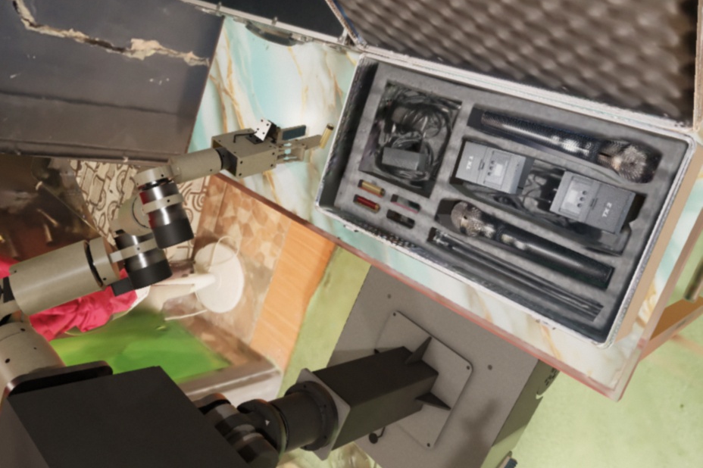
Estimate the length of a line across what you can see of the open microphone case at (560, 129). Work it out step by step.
True span ≈ 52.8 cm
Opposite edges: (336, 129), (699, 129)
Span in the image = 699 - 336 = 363 px
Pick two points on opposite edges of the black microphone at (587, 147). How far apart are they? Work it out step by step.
True span ≈ 24.9 cm
Opposite edges: (483, 113), (655, 170)
Span in the image = √((655 - 483)² + (170 - 113)²) = 181 px
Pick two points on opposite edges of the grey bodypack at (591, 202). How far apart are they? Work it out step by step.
True span ≈ 5.9 cm
Opposite edges: (584, 223), (600, 181)
Span in the image = √((600 - 584)² + (223 - 181)²) = 45 px
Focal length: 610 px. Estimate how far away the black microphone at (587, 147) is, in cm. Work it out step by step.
Distance = focal length × true span / span in the image = 610 × 24.9 / 181 = 83.9 cm
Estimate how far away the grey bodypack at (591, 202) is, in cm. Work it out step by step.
Distance = focal length × true span / span in the image = 610 × 5.9 / 45 = 80.0 cm
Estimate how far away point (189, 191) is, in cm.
239.0
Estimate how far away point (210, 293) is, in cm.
248.2
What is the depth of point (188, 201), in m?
2.399
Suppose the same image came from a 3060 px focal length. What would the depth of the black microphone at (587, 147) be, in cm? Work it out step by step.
Distance = focal length × true span / span in the image = 3060 × 24.9 / 181 = 421.0 cm
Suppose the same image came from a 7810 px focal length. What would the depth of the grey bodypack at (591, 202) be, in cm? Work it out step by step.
Distance = focal length × true span / span in the image = 7810 × 5.9 / 45 = 1024.0 cm
